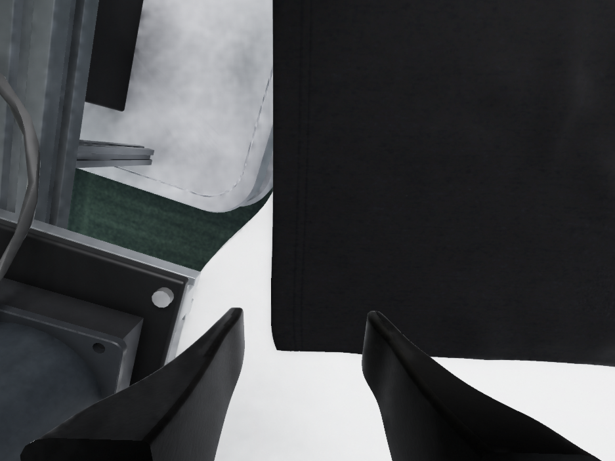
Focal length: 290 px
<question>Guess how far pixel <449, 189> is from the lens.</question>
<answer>About 17.6 cm</answer>
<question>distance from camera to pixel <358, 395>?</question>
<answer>About 21.3 cm</answer>
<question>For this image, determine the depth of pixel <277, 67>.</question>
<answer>About 15.7 cm</answer>
